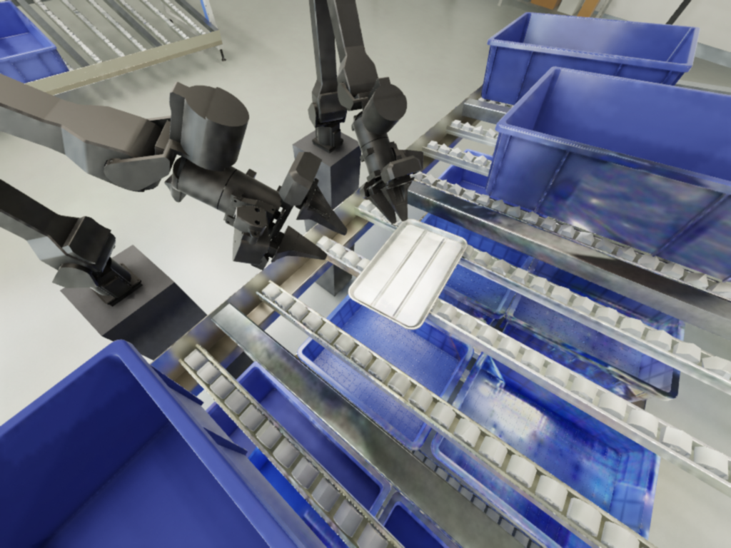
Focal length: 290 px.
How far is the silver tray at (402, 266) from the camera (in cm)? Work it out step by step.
Real size ~ 15.2 cm
Opposite edges: (378, 251), (443, 289)
Apparent size = sqrt((443 - 378)**2 + (289 - 251)**2) = 75 px
Depth = focal length * real size / apparent size = 290 * 15.2 / 75 = 58.8 cm
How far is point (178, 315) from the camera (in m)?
0.620
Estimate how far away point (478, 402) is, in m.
0.923
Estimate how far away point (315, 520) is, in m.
0.628
